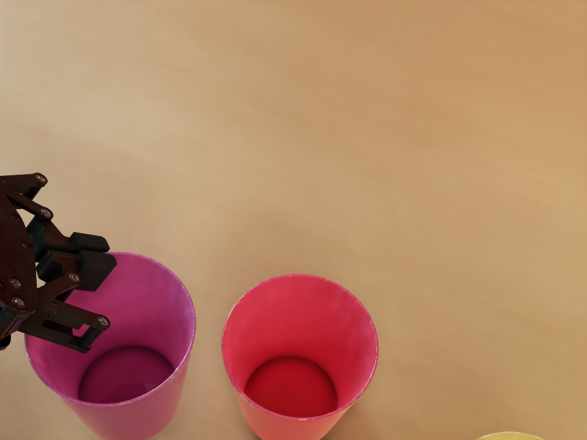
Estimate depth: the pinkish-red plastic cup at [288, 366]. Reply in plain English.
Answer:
That's 549 mm.
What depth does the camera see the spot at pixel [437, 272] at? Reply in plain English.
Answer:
Depth: 587 mm.
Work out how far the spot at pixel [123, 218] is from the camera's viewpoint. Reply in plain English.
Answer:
Its depth is about 591 mm.
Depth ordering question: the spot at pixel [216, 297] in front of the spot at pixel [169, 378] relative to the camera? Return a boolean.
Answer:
False
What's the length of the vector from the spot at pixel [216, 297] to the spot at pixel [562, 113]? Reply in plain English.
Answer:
roughly 262 mm
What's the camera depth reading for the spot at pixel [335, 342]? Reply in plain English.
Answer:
About 522 mm.
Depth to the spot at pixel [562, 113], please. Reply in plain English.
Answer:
Depth: 652 mm.
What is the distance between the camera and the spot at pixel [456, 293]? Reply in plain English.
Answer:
Around 581 mm.
